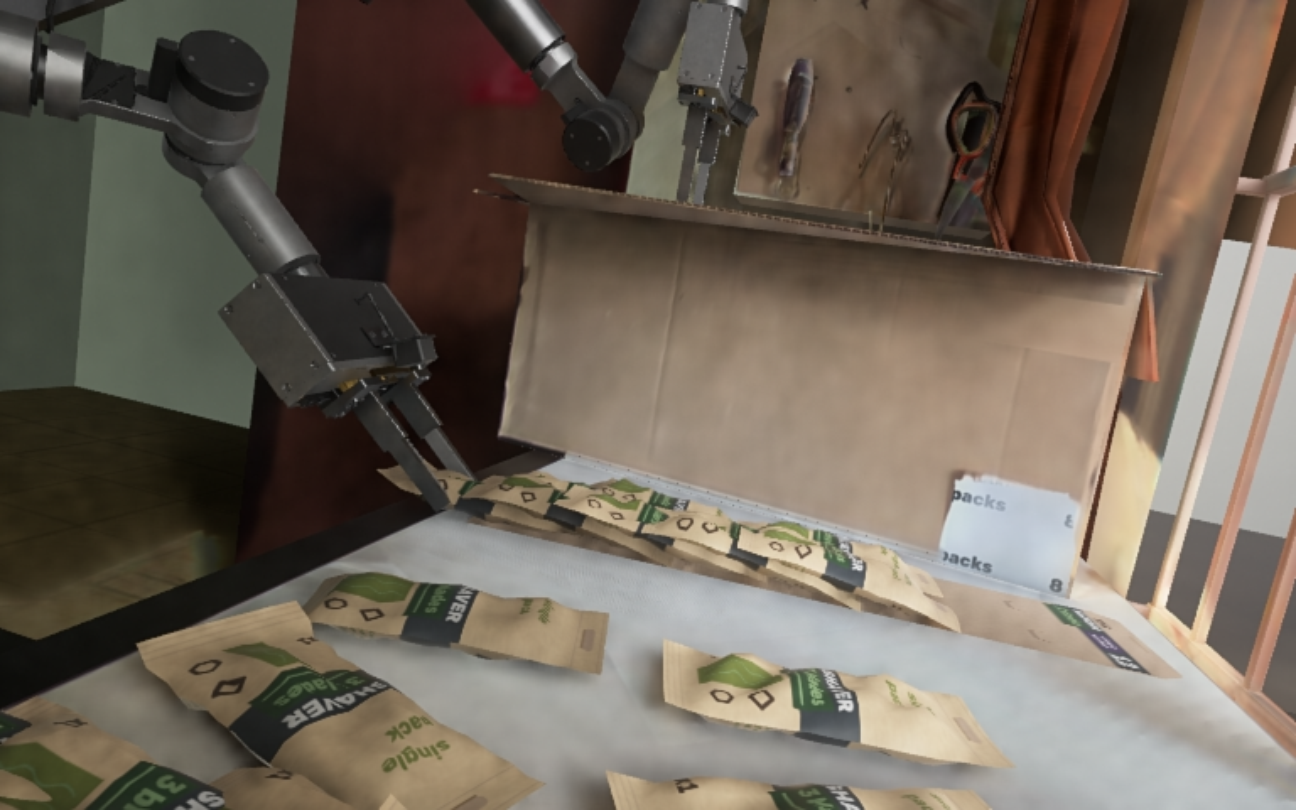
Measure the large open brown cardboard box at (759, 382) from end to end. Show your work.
Physical size ≈ 55.3 cm
Edges: (509, 345), (1108, 434)
Size in pixels = sqrt((1108 - 509)^2 + (434 - 345)^2) = 606 px
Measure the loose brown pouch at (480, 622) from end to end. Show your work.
Physical size ≈ 14.7 cm
Edges: (312, 597), (605, 642)
Size in pixels = sqrt((605 - 312)^2 + (642 - 597)^2) = 296 px
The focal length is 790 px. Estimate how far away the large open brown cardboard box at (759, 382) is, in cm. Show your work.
Distance from the camera = focal length * physical size / size in pixels = 790 * 55.3 / 606 = 72.1 cm
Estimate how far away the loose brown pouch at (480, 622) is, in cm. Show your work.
Distance from the camera = focal length * physical size / size in pixels = 790 * 14.7 / 296 = 39.2 cm
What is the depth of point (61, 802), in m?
0.207
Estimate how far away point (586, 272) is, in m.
0.790
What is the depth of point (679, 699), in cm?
34.0
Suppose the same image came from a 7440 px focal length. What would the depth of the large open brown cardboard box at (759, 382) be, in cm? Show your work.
Distance from the camera = focal length * physical size / size in pixels = 7440 * 55.3 / 606 = 678.9 cm
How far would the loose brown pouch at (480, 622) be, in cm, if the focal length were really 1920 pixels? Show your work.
Distance from the camera = focal length * physical size / size in pixels = 1920 * 14.7 / 296 = 95.4 cm
